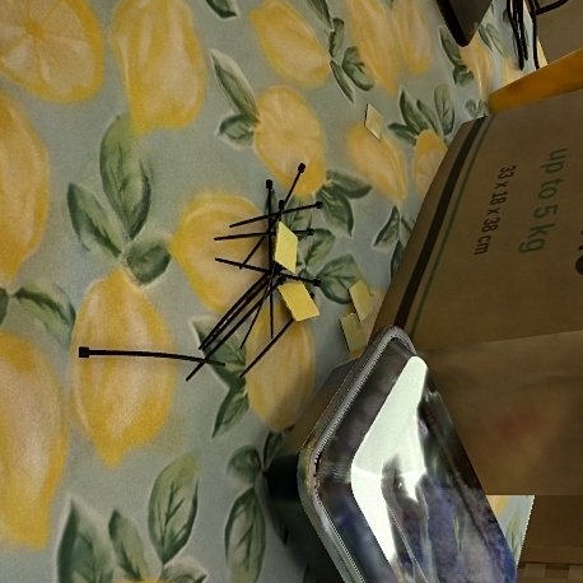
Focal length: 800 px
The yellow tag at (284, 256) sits 46.1 cm from the camera.
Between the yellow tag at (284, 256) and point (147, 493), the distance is 16.2 cm.
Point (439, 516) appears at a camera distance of 46.6 cm.
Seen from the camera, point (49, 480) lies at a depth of 32.1 cm.
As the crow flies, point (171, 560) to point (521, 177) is 39.3 cm.
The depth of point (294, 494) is 40.9 cm.
